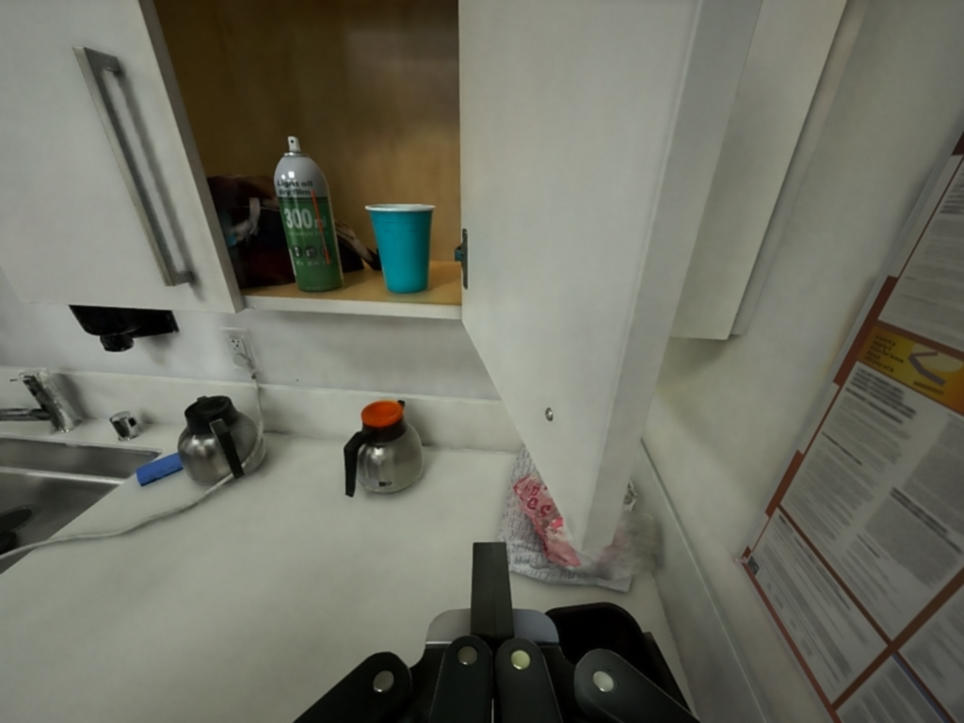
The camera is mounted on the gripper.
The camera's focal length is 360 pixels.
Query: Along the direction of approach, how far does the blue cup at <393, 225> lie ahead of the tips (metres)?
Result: 0.376 meters ahead.
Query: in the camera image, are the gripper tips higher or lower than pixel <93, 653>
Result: The gripper tips are higher in the camera image.
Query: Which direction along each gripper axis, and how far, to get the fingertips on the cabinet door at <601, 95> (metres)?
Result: It's 0.041 meters right, 0.170 meters up and 0.032 meters forward.
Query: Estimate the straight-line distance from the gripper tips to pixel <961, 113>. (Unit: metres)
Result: The fingertips are 0.414 meters from pixel <961, 113>.
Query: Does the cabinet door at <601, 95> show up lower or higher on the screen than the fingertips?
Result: In the photo, the cabinet door at <601, 95> appears higher than the fingertips.
